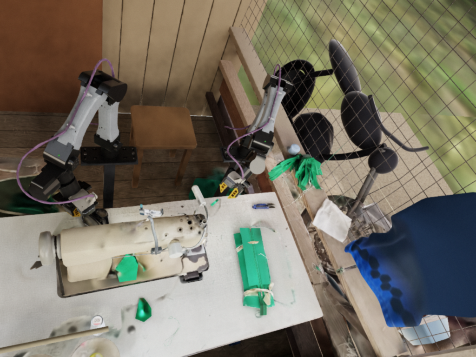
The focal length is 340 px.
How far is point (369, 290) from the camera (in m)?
1.297
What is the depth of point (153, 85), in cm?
228.8
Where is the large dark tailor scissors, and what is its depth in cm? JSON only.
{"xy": [94, 217], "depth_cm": 116.8}
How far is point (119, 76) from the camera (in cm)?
215.7
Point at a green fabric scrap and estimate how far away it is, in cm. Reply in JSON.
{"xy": [128, 265], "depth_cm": 112.4}
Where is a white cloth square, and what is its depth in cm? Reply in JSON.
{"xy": [330, 225], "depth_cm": 142.2}
